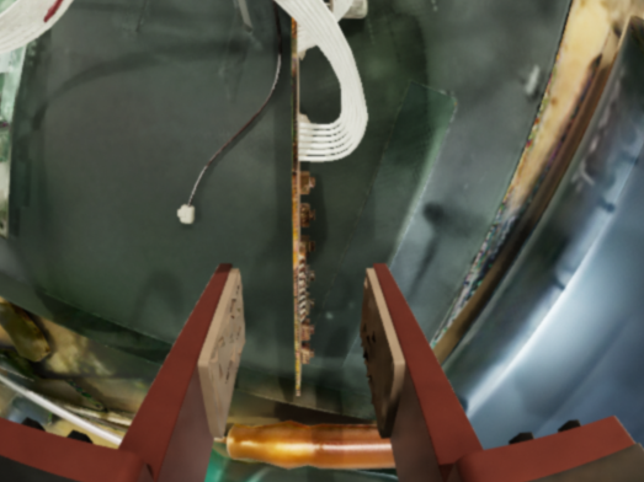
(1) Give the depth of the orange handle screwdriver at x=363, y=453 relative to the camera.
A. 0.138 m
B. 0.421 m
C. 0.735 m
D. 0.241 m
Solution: A. 0.138 m
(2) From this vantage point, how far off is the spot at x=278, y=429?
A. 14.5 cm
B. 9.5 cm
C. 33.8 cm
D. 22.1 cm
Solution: A. 14.5 cm
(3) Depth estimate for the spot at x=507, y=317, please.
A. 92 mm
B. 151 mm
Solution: B. 151 mm
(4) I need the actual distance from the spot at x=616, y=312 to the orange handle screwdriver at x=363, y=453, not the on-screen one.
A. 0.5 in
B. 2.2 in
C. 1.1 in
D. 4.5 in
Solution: D. 4.5 in
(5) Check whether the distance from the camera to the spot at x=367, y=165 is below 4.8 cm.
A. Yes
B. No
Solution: B. No
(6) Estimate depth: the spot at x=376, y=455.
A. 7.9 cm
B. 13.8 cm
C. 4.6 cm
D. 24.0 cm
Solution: B. 13.8 cm
